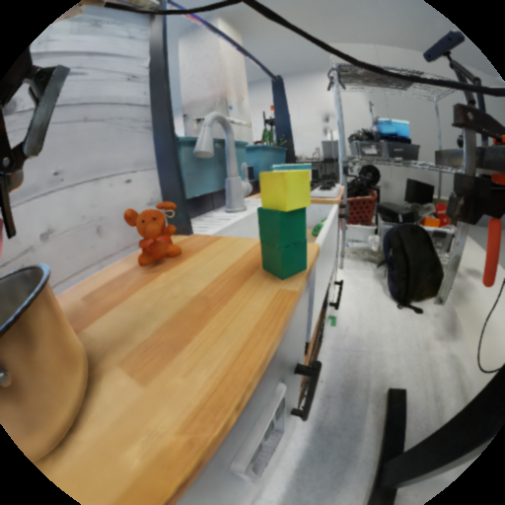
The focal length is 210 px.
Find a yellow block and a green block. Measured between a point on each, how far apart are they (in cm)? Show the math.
Yellow block: pixel (294, 193), depth ≈ 14.9 cm
Green block: pixel (276, 266), depth ≈ 17.4 cm
Offset in the image plane ≈ 5.6 cm
Depth offset = 17.4 − 14.9 = 2.5 cm
Total distance = √(offset in the image plane² + depth offset²) = √(5.6² + 2.5²) = 6.1 cm
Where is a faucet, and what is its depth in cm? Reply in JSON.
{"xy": [205, 133], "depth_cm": 32.3}
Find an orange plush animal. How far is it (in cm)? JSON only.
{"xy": [151, 225], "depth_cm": 20.8}
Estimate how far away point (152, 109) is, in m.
0.258
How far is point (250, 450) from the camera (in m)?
0.123
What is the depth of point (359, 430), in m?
0.401
